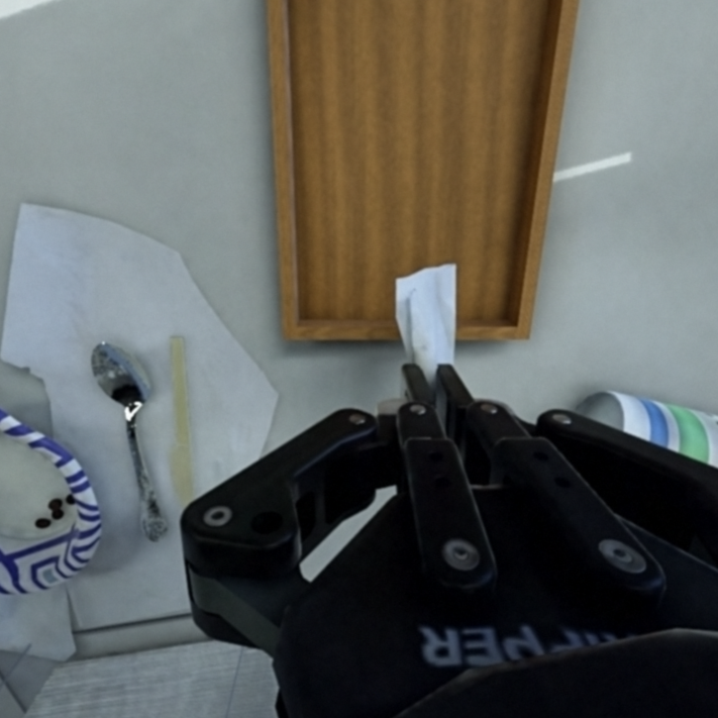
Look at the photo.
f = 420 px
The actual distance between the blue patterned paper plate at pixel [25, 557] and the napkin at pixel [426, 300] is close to 35.6 centimetres.
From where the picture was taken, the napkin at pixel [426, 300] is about 18.2 centimetres away.
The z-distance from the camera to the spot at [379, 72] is 22.1 centimetres.
